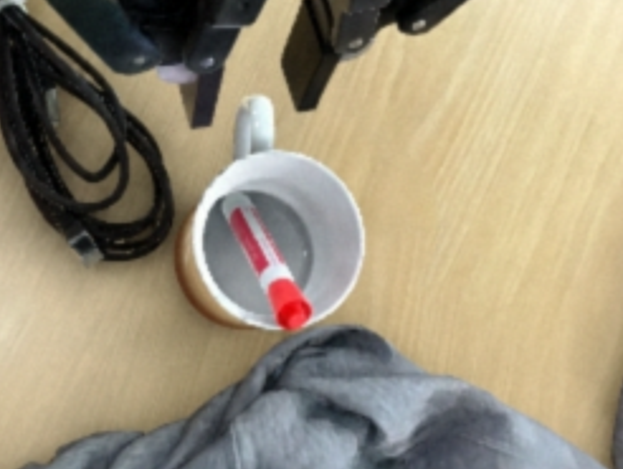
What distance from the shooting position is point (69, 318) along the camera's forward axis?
0.43 m

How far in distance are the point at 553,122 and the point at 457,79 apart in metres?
0.08

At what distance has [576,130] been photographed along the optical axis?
0.55 metres

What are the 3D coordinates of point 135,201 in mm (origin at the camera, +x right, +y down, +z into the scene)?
(-109, -20, 451)

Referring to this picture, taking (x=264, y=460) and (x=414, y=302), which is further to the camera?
(x=414, y=302)

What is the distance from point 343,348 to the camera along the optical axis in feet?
1.46

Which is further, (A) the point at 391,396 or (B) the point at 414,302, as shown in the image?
(B) the point at 414,302

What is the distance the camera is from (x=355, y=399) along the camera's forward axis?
0.40 m

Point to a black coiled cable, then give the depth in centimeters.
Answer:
(21, 95), 41.8 centimeters

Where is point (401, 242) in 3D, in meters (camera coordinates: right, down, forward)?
(0.061, 0.006, 0.498)

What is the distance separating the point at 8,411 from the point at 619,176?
17.86 inches

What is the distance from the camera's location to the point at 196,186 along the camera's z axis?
0.46 meters

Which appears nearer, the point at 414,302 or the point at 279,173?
the point at 279,173

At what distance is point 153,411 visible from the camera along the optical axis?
438 mm

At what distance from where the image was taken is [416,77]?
51.8cm

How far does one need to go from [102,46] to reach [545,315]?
1.378ft

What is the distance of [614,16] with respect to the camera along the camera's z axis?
57.5cm
